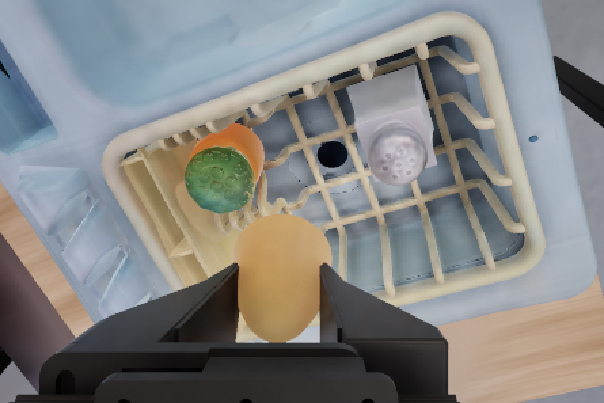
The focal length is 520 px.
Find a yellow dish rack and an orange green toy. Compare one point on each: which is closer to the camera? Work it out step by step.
Yellow dish rack: pixel (200, 244), depth: about 26.4 cm
Orange green toy: pixel (216, 181), depth: about 23.5 cm
Comparison: 23.5 < 26.4
Closer to the camera: orange green toy
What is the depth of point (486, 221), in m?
0.281
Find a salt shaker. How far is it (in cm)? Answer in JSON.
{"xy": [403, 136], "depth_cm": 20.6}
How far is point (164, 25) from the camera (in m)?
0.275
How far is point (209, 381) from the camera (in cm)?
8.5
